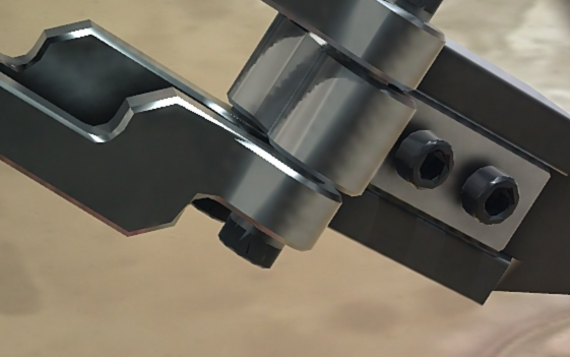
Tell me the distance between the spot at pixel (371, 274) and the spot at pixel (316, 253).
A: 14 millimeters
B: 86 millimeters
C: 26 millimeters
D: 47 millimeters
A
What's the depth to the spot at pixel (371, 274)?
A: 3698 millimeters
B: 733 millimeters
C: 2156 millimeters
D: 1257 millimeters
B
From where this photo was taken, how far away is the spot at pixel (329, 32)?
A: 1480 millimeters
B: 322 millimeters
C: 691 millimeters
B
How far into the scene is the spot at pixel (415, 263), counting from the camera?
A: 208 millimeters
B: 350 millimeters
B
